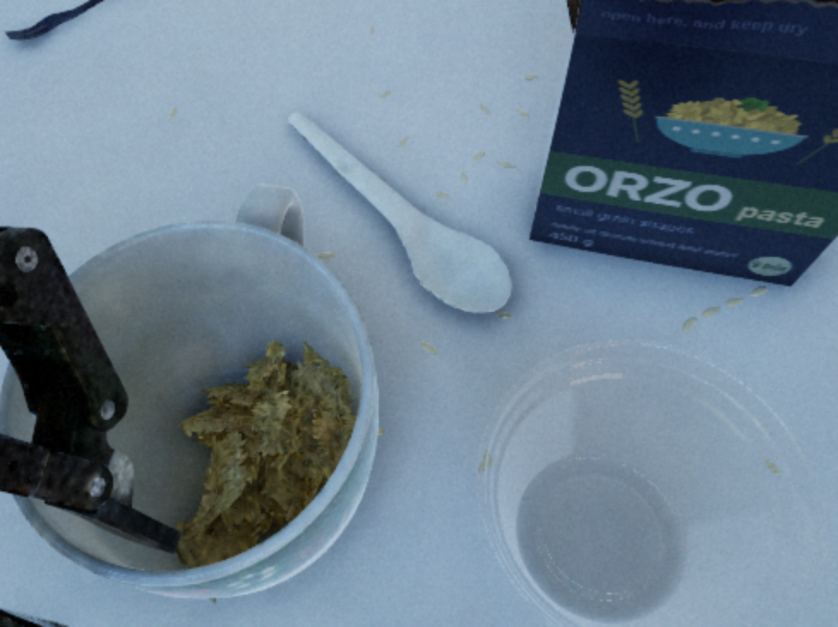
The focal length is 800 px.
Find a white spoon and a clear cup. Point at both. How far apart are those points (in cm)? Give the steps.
White spoon: at (434, 257), depth ≈ 35.8 cm
Clear cup: at (715, 513), depth ≈ 27.4 cm
Gap across the image ≈ 12.3 cm
Depth gap = 35.8 − 27.4 = 8.4 cm
Distance = √(gap across the image² + depth gap²) = √(12.3² + 8.4²) = 14.9 cm
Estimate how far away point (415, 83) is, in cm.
40.9
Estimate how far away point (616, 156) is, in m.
0.292
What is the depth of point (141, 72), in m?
0.436
